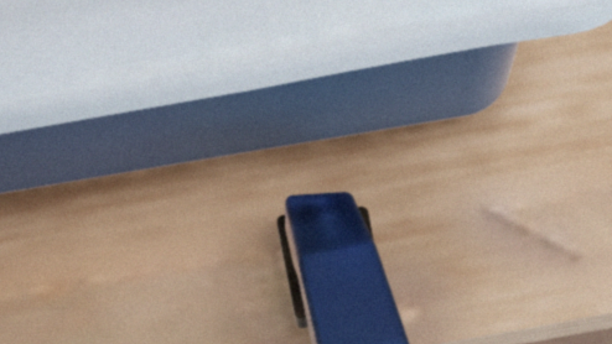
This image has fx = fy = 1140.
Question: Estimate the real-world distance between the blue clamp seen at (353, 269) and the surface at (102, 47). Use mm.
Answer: 64 mm.

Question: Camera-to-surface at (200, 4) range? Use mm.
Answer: 194 mm.

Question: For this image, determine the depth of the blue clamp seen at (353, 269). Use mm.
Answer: 218 mm.

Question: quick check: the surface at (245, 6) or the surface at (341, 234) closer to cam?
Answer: The surface at (245, 6).

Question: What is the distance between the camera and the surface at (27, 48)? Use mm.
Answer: 191 mm.

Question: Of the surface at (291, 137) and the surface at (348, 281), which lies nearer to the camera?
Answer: The surface at (348, 281).

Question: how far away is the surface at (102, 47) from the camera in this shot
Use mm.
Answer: 191 mm.

